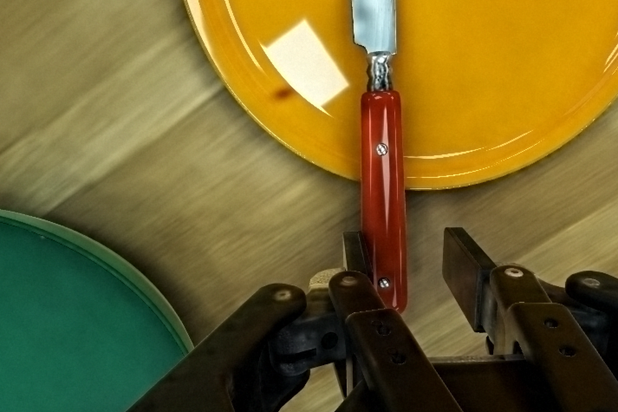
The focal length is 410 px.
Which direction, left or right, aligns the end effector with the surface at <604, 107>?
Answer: Right.
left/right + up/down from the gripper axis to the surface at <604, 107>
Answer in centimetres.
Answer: Right by 7.5 centimetres; up by 5.5 centimetres.
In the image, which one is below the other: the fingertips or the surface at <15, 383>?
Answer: The surface at <15, 383>.
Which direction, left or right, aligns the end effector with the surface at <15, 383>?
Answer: Left.
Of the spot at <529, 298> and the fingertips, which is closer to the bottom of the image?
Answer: The spot at <529, 298>.
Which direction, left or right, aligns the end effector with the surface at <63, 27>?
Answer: Left.
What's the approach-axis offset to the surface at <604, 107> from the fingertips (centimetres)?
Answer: Approx. 0.7 centimetres.
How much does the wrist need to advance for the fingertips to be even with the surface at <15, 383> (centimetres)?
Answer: Approx. 0.6 centimetres.
